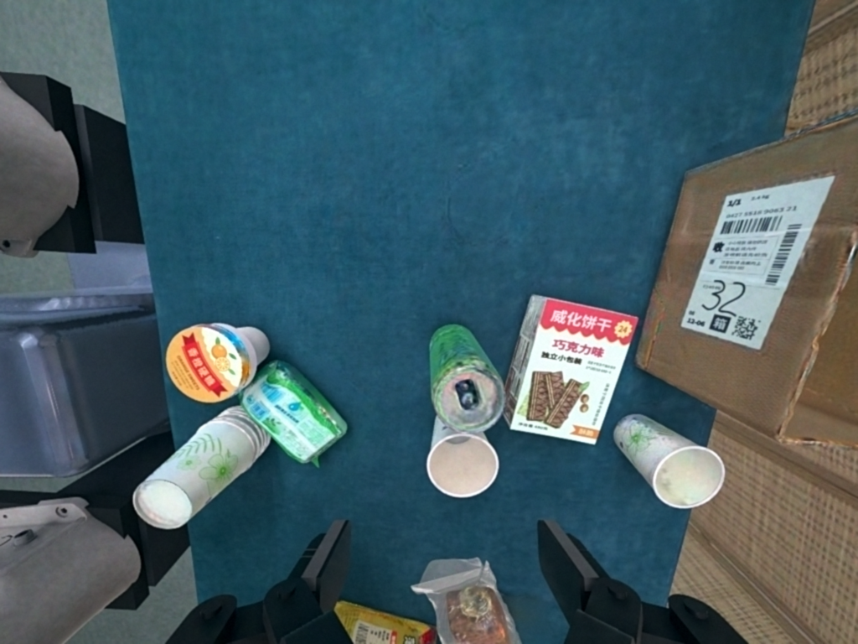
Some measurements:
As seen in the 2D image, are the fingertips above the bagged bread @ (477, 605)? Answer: Yes.
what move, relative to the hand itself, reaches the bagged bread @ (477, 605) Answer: 56mm right, 236mm down, 267mm forward.
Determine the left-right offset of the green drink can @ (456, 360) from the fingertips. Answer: 14mm right.
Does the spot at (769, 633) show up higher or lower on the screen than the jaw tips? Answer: Lower.
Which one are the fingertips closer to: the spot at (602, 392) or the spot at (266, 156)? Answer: The spot at (602, 392).
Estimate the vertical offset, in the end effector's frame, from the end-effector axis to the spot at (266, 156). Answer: 300mm up.
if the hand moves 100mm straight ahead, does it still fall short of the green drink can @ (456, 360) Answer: No.
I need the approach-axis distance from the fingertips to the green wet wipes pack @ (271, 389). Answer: 189mm.
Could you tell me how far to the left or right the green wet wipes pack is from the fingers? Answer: 189mm left.
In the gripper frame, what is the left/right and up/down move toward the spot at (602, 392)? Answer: 183mm right, 45mm up.
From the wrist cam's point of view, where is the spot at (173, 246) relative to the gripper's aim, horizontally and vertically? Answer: 302mm left, 210mm up.
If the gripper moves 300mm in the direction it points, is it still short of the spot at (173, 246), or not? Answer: No.
